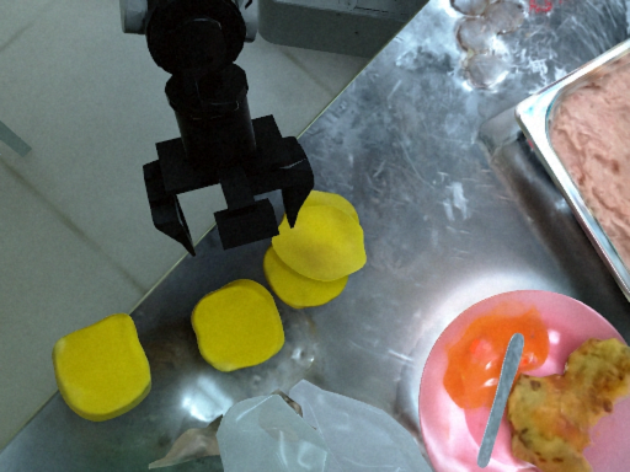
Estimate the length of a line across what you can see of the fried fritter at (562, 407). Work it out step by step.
Actual span ≈ 13.6 cm
Edges: (534, 465), (597, 338)
Apparent span = √((597 − 534)² + (465 − 338)²) = 142 px
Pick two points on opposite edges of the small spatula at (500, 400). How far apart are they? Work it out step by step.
Actual span ≈ 13.5 cm
Edges: (481, 468), (519, 333)
Apparent span = √((519 − 481)² + (468 − 333)²) = 140 px
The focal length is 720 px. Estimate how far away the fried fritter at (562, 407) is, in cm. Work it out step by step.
Distance from the camera = focal length × actual span / apparent span = 720 × 13.6 / 142 = 69.0 cm
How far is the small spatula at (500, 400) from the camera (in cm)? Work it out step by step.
Distance from the camera = focal length × actual span / apparent span = 720 × 13.5 / 140 = 69.4 cm
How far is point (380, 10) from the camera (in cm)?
137.6
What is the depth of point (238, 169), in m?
0.543
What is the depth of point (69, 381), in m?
0.639
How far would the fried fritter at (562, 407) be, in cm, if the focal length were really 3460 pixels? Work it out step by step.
Distance from the camera = focal length × actual span / apparent span = 3460 × 13.6 / 142 = 331.4 cm
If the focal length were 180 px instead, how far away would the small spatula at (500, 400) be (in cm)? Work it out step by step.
Distance from the camera = focal length × actual span / apparent span = 180 × 13.5 / 140 = 17.4 cm
